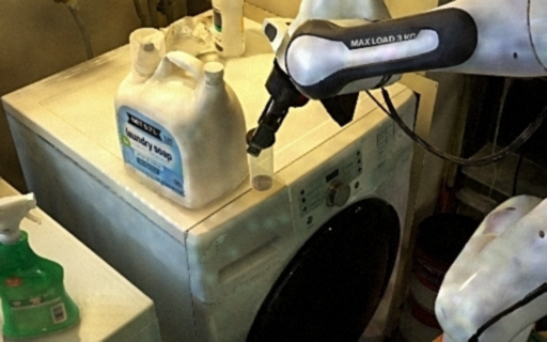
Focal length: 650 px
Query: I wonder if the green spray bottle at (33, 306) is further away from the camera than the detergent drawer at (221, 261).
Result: no
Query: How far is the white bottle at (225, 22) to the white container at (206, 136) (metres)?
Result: 0.565 metres
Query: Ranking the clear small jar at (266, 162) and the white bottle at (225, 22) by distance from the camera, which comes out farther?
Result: the white bottle
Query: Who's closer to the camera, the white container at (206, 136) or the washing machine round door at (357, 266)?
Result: the white container
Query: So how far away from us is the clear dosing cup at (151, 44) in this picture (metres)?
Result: 1.110 metres
